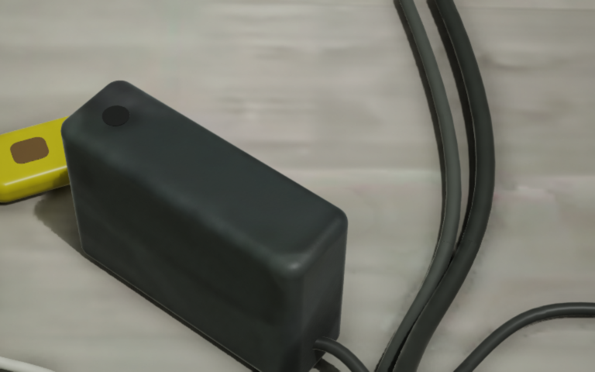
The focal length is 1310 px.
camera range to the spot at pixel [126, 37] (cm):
48.6
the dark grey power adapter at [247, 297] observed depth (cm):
36.6
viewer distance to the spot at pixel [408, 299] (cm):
41.2
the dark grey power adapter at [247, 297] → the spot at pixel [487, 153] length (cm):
11.6
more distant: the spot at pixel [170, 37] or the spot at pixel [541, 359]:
spot at pixel [170, 37]
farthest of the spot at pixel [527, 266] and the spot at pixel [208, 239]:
spot at pixel [527, 266]
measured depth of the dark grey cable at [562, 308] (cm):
40.5
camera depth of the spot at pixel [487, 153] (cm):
44.0
